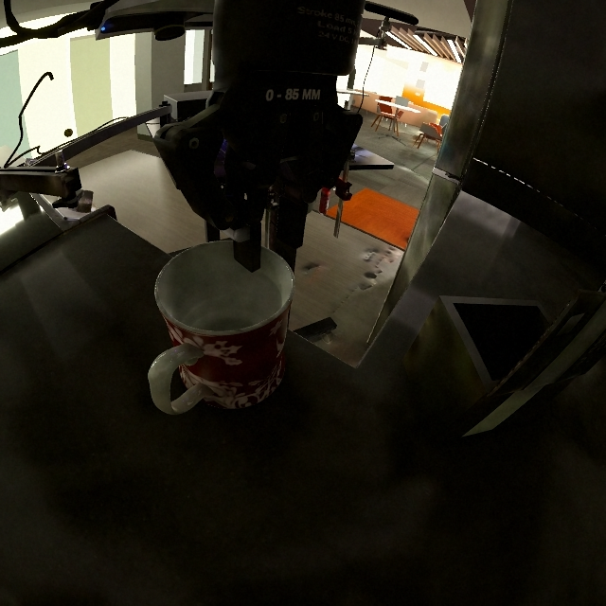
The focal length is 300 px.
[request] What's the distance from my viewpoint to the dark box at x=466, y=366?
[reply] approximately 17.8 cm
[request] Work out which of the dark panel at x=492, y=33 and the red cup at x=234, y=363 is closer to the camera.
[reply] the red cup
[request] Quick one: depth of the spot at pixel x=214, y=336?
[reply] approximately 15.6 cm
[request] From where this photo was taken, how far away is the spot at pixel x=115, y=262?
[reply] approximately 32.6 cm
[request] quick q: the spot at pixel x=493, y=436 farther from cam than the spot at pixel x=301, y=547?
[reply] yep
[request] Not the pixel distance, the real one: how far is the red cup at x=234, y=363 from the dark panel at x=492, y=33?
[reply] approximately 92.5 cm
